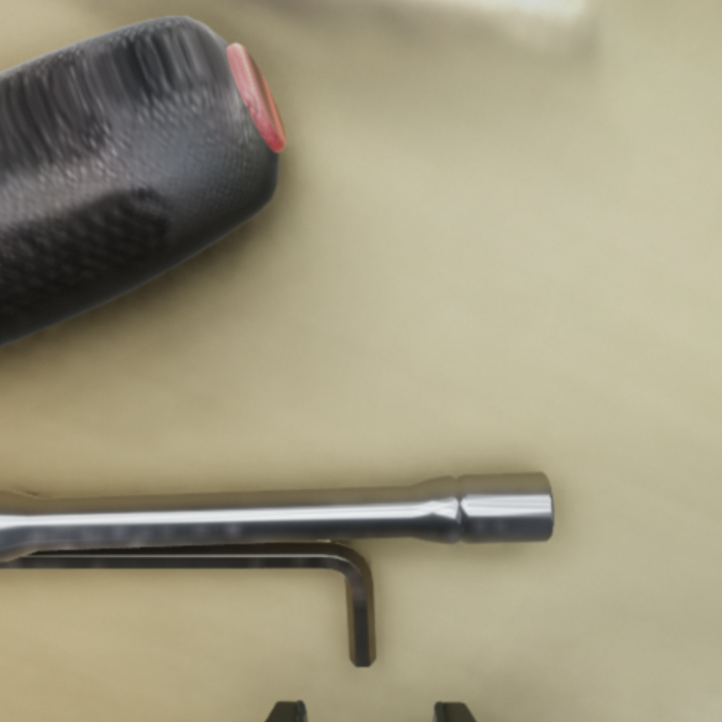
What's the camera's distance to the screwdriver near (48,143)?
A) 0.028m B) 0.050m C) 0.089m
C)
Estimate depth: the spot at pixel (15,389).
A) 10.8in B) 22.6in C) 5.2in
C)
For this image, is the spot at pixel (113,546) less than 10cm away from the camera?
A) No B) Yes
A)
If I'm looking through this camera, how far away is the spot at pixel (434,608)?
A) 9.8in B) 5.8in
B)
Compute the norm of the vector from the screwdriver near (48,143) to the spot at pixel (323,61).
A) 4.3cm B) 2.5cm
A)
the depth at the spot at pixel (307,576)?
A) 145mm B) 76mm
A)
